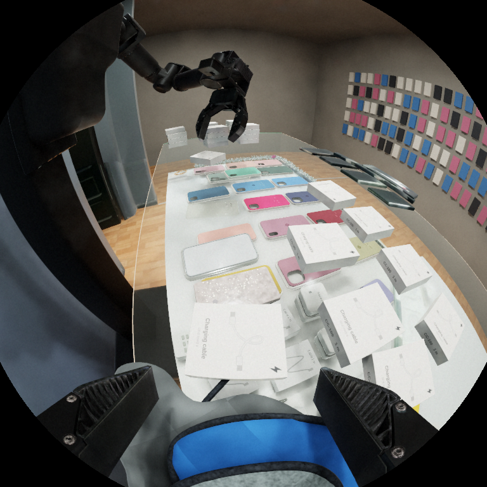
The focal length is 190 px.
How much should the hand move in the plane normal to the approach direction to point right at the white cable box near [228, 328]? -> Left 0.3 inches; up 0.6 inches
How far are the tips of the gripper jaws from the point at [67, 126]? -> 17.0 inches
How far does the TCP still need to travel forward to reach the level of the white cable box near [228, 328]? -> 1.8 inches
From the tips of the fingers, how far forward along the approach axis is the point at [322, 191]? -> 8.3 inches
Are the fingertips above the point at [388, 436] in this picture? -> Yep
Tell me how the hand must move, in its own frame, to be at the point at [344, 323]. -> Right 3.8 inches; up 0.5 inches; forward 1.7 inches
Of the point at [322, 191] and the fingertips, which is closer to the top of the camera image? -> The point at [322, 191]
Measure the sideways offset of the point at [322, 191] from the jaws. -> Right 6.1 inches
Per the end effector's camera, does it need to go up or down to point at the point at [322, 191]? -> Up
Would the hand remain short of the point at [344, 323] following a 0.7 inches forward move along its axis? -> Yep
